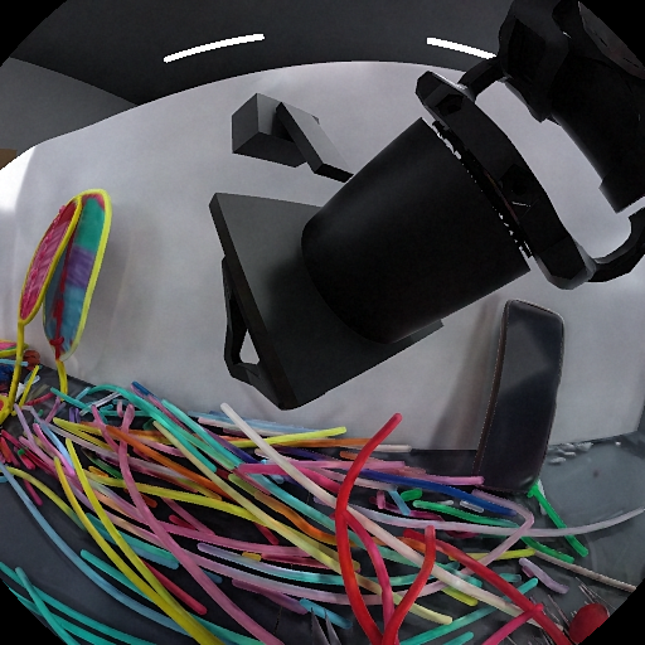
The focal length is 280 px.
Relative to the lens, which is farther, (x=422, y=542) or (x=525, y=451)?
(x=525, y=451)

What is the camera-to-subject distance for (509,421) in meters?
0.194

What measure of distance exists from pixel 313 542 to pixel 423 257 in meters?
0.166

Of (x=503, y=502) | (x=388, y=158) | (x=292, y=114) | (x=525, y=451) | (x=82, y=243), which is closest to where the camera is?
(x=388, y=158)

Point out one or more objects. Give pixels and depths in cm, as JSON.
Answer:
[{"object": "black rectangular slab", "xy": [514, 440], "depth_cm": 18.9}, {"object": "long whitish rod", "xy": [257, 441], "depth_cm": 18.8}, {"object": "pale yellow strand", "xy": [333, 563], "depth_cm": 11.7}]

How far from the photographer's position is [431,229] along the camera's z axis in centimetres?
5.9

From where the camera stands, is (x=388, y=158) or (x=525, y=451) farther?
(x=525, y=451)

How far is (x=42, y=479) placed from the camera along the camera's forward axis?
132mm

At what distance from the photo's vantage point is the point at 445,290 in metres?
0.069

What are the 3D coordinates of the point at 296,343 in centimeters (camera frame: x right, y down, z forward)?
(-0.7, 0.5, 7.1)

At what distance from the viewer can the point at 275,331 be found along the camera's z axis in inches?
2.69

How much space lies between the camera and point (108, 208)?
226 millimetres

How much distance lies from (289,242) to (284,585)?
0.554 feet

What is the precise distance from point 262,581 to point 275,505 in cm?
5.2

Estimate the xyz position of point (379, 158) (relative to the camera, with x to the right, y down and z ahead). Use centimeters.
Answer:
(1.6, -4.6, 6.8)

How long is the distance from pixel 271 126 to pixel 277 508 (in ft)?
0.693

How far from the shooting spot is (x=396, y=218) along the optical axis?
0.063m

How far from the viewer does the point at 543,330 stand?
20.8 centimetres
